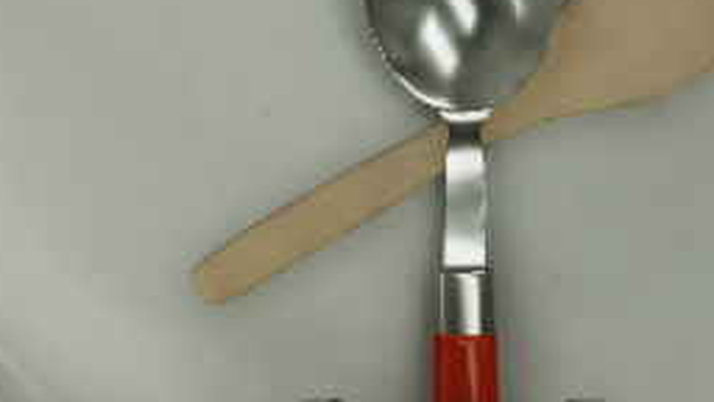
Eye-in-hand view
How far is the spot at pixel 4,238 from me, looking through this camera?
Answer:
about 240 millimeters
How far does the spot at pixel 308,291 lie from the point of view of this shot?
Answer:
about 233 millimeters
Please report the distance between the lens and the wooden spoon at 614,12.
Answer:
about 213 millimeters
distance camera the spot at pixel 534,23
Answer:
about 211 millimeters
